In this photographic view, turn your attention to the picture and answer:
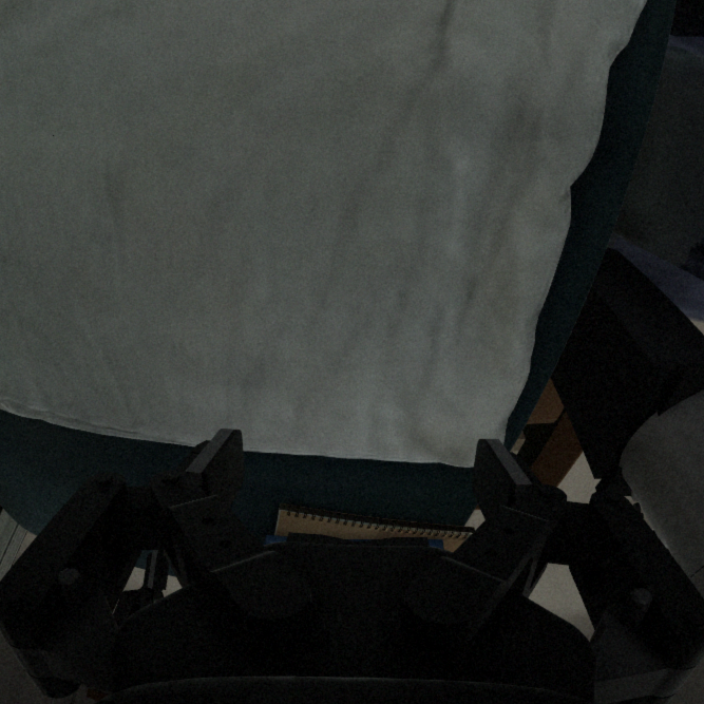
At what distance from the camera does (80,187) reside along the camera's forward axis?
0.214 metres

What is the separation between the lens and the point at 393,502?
0.393 m

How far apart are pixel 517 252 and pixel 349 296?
10.6 cm

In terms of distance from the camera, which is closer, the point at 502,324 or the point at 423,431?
the point at 502,324

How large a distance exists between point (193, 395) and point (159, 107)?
0.211 meters

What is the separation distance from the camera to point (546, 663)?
0.048m

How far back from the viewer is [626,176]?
0.198 m

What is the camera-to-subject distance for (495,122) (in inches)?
7.47

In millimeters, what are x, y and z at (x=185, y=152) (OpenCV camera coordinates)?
(-94, -112, 205)

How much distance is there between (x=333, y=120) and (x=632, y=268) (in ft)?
1.676

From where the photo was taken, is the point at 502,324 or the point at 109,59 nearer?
the point at 109,59

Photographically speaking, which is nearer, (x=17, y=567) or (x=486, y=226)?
(x=17, y=567)

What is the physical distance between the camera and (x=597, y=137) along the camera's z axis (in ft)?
0.608

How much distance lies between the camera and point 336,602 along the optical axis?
0.064 metres

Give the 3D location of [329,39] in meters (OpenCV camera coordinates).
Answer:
(-0.012, -0.156, 0.168)

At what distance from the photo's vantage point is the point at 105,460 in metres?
0.385

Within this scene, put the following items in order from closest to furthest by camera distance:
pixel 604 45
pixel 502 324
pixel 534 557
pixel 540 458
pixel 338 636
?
pixel 338 636, pixel 534 557, pixel 604 45, pixel 502 324, pixel 540 458

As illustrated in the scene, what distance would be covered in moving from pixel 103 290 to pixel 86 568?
241mm

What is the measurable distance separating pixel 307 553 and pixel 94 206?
0.252 metres

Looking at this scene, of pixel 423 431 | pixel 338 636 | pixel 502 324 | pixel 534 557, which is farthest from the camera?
pixel 423 431

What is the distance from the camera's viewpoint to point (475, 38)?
16.3cm

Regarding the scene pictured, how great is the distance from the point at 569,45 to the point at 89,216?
0.300 metres

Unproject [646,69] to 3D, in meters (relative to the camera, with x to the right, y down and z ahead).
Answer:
(0.165, -0.163, 0.157)
